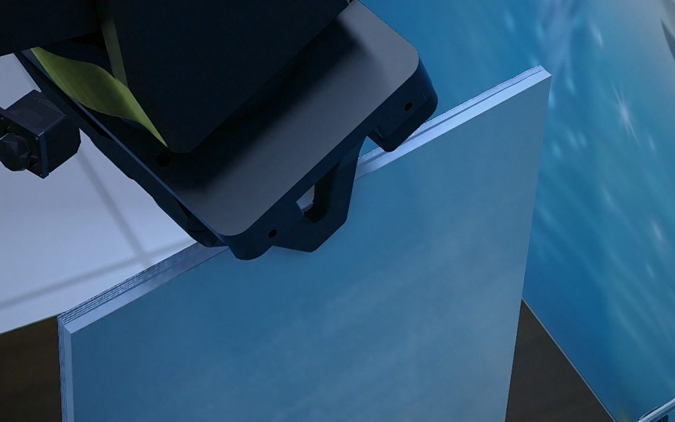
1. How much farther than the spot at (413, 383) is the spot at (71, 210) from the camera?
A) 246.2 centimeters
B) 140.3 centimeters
B
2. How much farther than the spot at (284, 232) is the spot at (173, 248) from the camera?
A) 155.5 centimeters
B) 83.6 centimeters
A
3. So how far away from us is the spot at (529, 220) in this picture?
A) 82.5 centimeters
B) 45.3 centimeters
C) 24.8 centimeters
A
